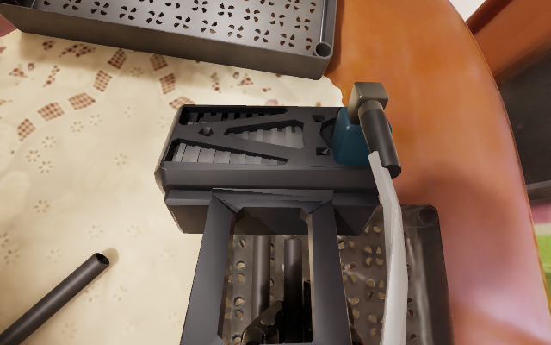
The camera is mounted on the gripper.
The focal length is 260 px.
What's the offset between my fingertips and the black tray at (187, 48), per axis of my own frame in centimeters? A rough figure will do. Answer in a sentence.
Answer: Getting the fingertips onto the black tray at (187, 48) requires moving 9 cm to the left, 21 cm up and 4 cm forward.
